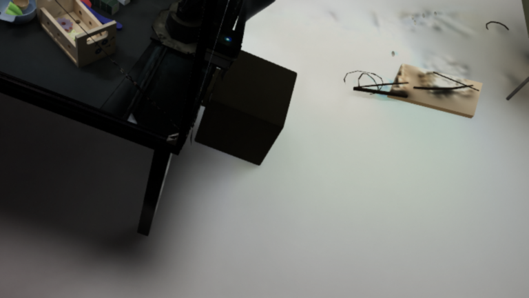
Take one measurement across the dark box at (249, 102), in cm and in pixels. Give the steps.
Physical size ≈ 49.3 cm
Edges: (230, 154), (265, 60)
Apparent size = sqrt((265 - 230)^2 + (154 - 60)^2) = 100 px
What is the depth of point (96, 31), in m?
1.272
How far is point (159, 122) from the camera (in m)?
1.329
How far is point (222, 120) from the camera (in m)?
2.040
